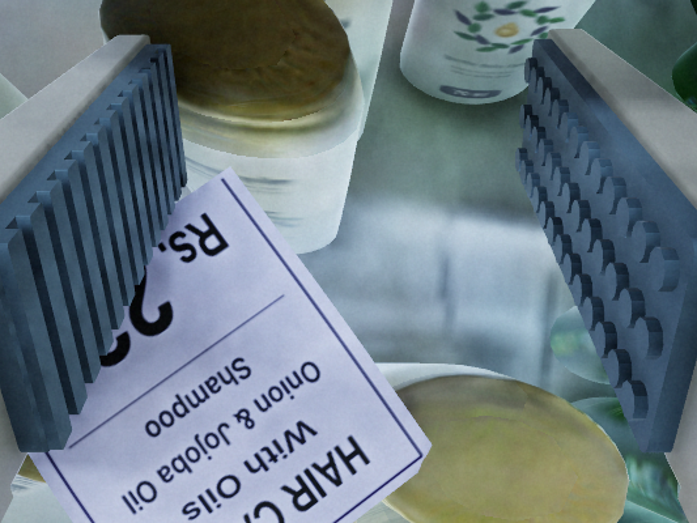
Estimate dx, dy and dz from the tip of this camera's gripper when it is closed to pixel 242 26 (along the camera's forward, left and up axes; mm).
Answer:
(2, 15, 12)

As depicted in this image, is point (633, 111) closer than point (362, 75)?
Yes

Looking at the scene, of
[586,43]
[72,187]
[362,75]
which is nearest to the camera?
[72,187]

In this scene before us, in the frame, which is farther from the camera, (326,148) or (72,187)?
(326,148)

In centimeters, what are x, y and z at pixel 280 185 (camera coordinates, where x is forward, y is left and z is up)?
(14.3, 1.3, 1.4)

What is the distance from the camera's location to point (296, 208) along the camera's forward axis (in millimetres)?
166

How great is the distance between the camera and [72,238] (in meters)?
0.064

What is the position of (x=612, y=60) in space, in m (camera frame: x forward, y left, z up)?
(0.085, -0.029, 0.022)

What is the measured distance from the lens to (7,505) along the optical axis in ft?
0.192

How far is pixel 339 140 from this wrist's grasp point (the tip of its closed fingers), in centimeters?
2.1

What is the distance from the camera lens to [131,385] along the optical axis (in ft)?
0.314

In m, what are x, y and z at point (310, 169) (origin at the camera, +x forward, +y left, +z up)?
(0.134, 0.007, 0.016)

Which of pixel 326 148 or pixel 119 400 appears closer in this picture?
pixel 119 400

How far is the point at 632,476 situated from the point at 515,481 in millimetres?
79

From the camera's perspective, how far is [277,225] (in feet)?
0.607

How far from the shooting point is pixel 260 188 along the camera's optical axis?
5.78 inches

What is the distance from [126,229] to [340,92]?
43mm

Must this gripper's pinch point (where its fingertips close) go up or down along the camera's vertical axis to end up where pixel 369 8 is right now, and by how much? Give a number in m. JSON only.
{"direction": "up", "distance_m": 0.026}

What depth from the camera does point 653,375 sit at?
0.192 ft

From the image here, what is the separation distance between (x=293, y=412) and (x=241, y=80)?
0.045 meters

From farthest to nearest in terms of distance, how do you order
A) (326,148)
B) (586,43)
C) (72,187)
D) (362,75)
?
(362,75)
(326,148)
(586,43)
(72,187)

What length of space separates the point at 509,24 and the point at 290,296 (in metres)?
0.116

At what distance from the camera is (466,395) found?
0.101 m

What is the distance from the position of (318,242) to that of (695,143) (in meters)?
0.161

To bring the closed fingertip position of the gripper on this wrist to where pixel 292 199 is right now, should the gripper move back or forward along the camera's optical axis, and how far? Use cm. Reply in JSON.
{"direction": "forward", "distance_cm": 5.2}

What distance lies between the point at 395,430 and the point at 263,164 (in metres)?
0.052

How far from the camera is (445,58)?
0.213 m
